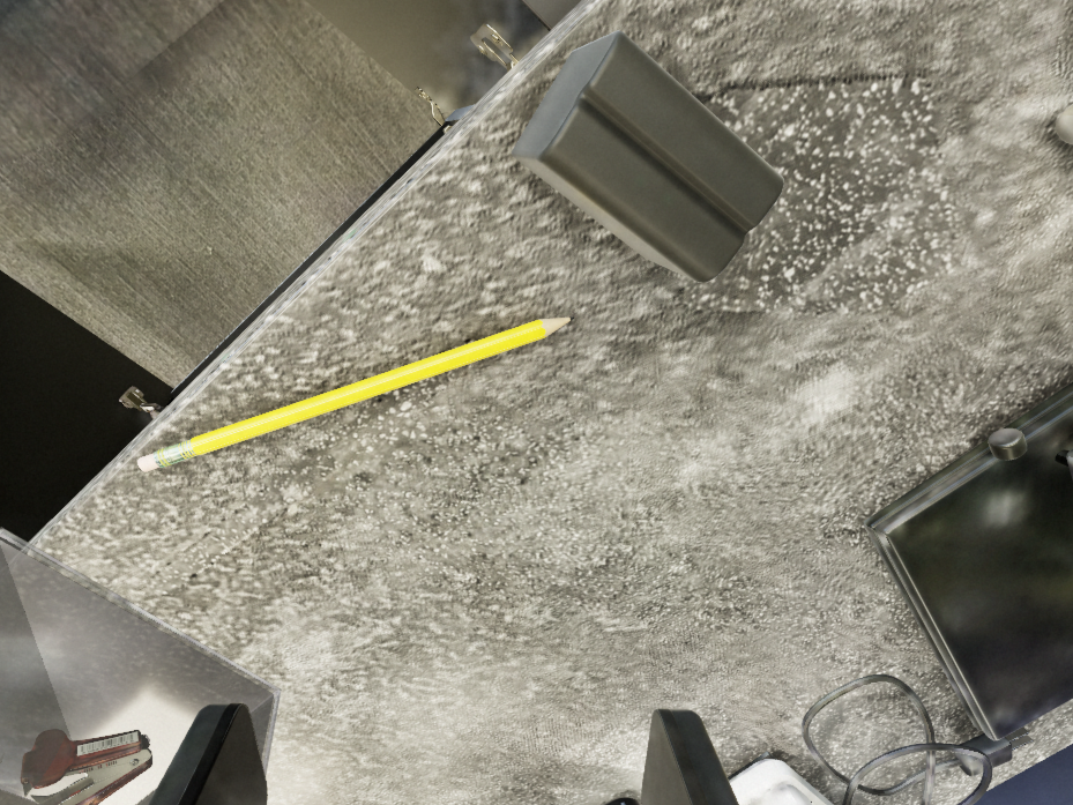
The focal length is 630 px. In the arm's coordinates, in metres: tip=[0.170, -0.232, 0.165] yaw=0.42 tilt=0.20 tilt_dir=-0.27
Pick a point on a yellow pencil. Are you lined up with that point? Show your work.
Yellow pencil: pixel (260, 420)
Going straight down, the gripper lands at: (404, 372)
Error right in the image ≈ -0.060 m
Error up in the image ≈ -0.018 m
Image right, in the arm's axes = (cos(yaw), sin(yaw)) = (cos(0.42), sin(0.42)) = (0.913, 0.408)
Image up, in the arm's axes = (-sin(yaw), cos(yaw)) = (-0.408, 0.913)
Move = error right × image right + error up × image up = -0.060 × (0.913, 0.408) + (-0.018) × (-0.408, 0.913) = (-0.047, -0.041) m
New position = tip + move = (0.170, -0.232) + (-0.047, -0.041) = (0.123, -0.273) m
Length of the move = √((-0.047)² + (-0.041)²) = 0.062 m
Lined up (within 0.02 m)? 0.062 ≥ 0.02, so no
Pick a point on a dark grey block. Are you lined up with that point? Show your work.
Dark grey block: pixel (691, 195)
Going straight down, the gripper lands at: (404, 372)
Error right in the image ≈ 0.088 m
Error up in the image ≈ 0.068 m
Image right, in the arm's axes = (cos(yaw), sin(yaw)) = (cos(0.42), sin(0.42)) = (0.913, 0.408)
Image up, in the arm's axes = (-sin(yaw), cos(yaw)) = (-0.408, 0.913)
Move = error right × image right + error up × image up = 0.088 × (0.913, 0.408) + 0.068 × (-0.408, 0.913) = (0.053, 0.098) m
New position = tip + move = (0.170, -0.232) + (0.053, 0.098) = (0.223, -0.134) m
Length of the move = √(0.053² + 0.098²) = 0.111 m
Lined up (within 0.02 m)? 0.111 ≥ 0.02, so no
